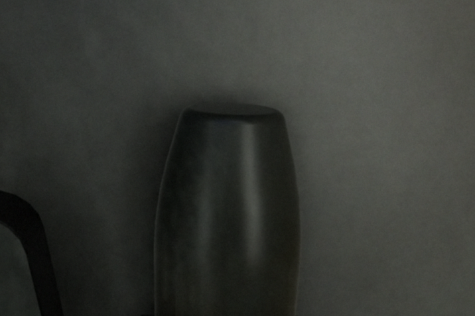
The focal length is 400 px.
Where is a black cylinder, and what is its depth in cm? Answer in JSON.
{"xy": [247, 304], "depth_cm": 8.9}
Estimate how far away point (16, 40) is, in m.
0.101
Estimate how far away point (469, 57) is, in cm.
12.7
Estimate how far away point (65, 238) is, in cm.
11.9
